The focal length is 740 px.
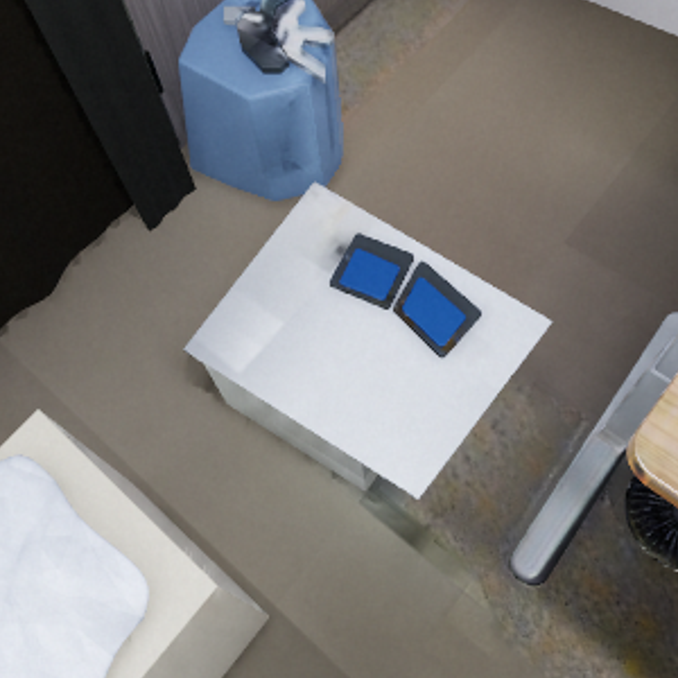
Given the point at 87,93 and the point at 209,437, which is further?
the point at 209,437

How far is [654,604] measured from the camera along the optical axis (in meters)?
1.438

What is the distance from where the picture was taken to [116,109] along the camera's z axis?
4.904ft

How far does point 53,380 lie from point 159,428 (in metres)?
0.294

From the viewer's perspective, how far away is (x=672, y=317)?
163.1 centimetres

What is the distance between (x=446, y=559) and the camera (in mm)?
1488

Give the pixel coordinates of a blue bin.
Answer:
(249, 152)

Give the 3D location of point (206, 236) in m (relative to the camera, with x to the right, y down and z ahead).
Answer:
(-0.336, -0.262, 1.831)

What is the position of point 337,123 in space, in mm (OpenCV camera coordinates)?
(-4, -522, 1744)

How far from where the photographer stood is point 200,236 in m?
1.832

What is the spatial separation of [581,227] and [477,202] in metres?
0.246

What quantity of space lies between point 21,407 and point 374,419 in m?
0.874

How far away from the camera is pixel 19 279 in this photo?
1.640 meters

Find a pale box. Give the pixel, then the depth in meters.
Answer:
(152, 613), 1.013 meters

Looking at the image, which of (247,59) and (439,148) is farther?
(439,148)

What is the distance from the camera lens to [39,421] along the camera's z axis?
3.722 feet

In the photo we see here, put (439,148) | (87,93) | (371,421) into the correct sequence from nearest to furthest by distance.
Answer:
(371,421) < (87,93) < (439,148)

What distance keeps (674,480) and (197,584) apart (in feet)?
2.081

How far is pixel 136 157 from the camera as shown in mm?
1635
